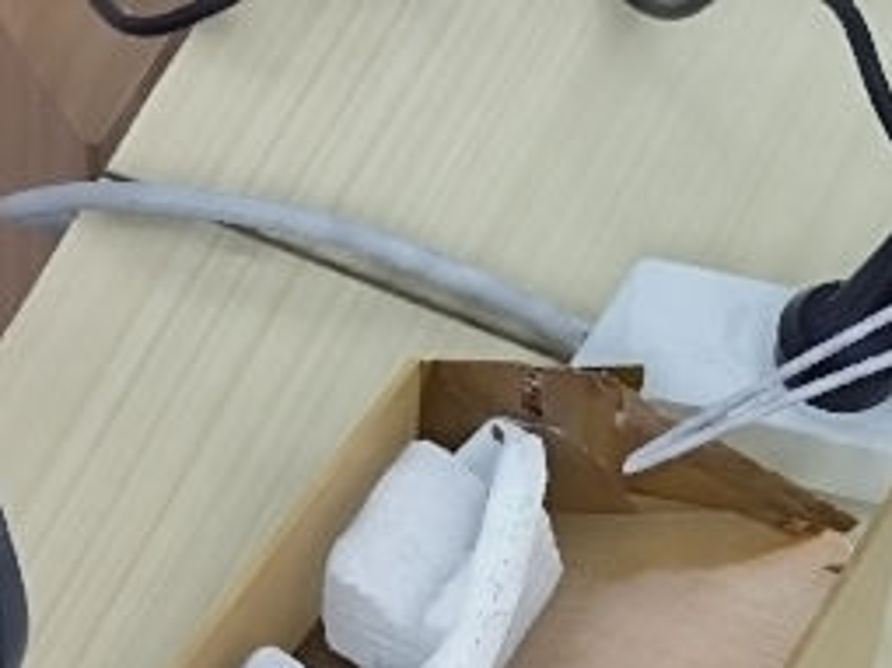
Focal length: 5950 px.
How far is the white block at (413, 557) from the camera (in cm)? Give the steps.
True size ≈ 5.8 cm
Edge pixels: (353, 519), (524, 629)
Size in pixels = √((524 - 353)² + (629 - 519)²) = 203 px
Depth = focal length · true size / size in pixels = 5950 · 5.8 / 203 = 170.0 cm
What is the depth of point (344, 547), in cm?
162.9
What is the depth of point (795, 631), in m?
1.613
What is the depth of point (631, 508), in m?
1.675
